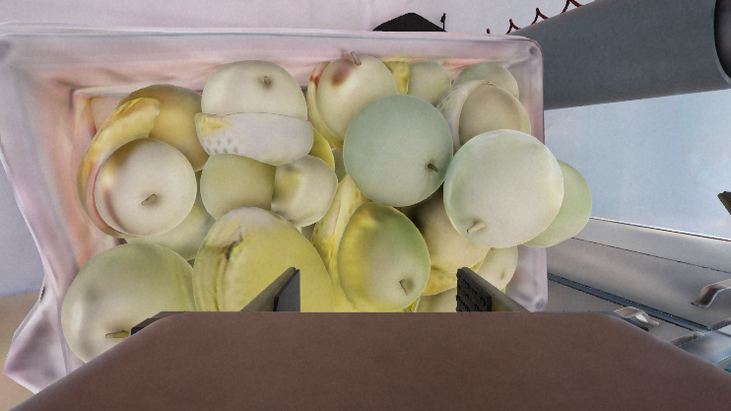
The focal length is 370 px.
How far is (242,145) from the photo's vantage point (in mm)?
303

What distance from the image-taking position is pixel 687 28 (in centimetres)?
47.6

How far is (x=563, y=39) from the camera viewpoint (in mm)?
634

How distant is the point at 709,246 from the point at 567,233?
3.678 feet

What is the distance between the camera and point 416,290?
0.322m

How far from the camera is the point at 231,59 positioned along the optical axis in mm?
312

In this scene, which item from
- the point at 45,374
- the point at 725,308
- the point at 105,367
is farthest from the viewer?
the point at 725,308

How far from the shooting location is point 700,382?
6.3 cm

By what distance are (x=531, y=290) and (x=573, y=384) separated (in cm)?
46.6

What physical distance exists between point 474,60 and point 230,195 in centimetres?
29.5

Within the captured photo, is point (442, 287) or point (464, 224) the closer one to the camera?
point (464, 224)

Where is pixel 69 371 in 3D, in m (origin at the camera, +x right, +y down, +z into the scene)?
(-0.226, 0.127, 0.286)

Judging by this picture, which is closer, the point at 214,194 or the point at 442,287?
the point at 214,194

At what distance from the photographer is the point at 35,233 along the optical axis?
26.6 centimetres

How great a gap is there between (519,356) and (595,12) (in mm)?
706

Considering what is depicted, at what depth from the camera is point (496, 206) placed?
0.909ft

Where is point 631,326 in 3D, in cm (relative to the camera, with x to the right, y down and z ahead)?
(6.5, 2.9, 9.0)
